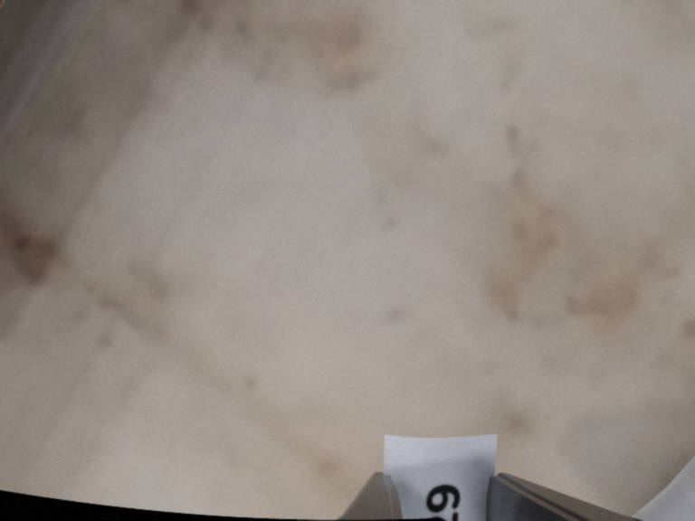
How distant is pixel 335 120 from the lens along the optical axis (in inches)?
6.35

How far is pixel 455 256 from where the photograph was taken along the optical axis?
165 millimetres

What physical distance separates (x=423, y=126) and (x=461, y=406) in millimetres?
69

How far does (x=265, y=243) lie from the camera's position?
16.4 centimetres

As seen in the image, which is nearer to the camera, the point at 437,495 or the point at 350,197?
the point at 437,495

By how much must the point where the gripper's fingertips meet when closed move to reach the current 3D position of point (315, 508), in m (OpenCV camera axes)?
(-0.022, 0.024, 0.060)

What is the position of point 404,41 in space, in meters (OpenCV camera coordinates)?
(0.013, -0.051, 0.160)

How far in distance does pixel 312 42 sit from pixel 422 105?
29 millimetres

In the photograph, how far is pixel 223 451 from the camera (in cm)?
16.9

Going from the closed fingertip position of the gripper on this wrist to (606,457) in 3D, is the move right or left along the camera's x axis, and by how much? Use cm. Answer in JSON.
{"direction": "right", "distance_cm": 5.1}

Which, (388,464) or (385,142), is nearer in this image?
(388,464)

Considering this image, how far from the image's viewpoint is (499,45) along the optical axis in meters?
0.16

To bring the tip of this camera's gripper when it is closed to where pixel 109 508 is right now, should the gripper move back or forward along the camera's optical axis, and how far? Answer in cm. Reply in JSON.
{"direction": "back", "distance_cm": 9.6}

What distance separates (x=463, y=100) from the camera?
162 millimetres

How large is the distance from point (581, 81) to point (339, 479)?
0.11 metres

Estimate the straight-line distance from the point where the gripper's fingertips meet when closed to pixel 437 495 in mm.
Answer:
1

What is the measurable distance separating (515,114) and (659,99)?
35mm

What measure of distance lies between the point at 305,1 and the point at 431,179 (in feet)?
0.17

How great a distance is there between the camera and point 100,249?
0.16m

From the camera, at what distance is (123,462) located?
0.17 metres

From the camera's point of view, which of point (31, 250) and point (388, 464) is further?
point (31, 250)

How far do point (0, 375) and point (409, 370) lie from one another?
0.327 ft

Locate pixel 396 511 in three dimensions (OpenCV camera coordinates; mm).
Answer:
(6, 28, 77)

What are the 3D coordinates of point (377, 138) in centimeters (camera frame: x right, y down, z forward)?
(0.7, -2.9, 16.2)

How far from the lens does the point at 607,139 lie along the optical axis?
0.536 ft
